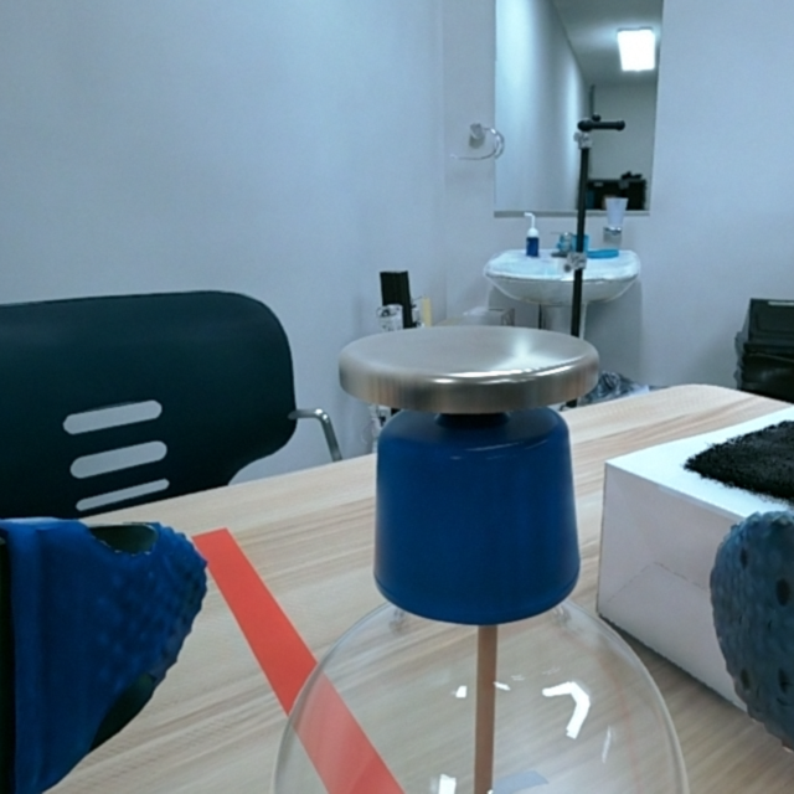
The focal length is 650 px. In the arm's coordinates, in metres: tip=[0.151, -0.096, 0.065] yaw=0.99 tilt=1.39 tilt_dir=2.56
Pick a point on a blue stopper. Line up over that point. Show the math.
Blue stopper: at (454, 465)
Spot straight below the gripper: (460, 725)
Error right in the picture: about 0.000 m
Error up in the picture: about 0.008 m
Picture right, in the arm's axes = (cos(yaw), sin(yaw)) = (cos(0.99), sin(0.99)) = (0.549, 0.836)
Picture up, in the arm's axes = (-sin(yaw), cos(yaw)) = (-0.836, 0.549)
Move = error right * picture right + error up * picture up = 0.000 * (0.549, 0.836) + 0.008 * (-0.836, 0.549) = (-0.007, 0.004) m
Goal = tip + move = (0.151, -0.096) + (-0.007, 0.004) = (0.144, -0.092) m
Distance to move = sqrt((-0.007)^2 + 0.004^2) = 0.008 m
Lined up to begin with (within 0.02 m)? 0.008 < 0.02, so yes
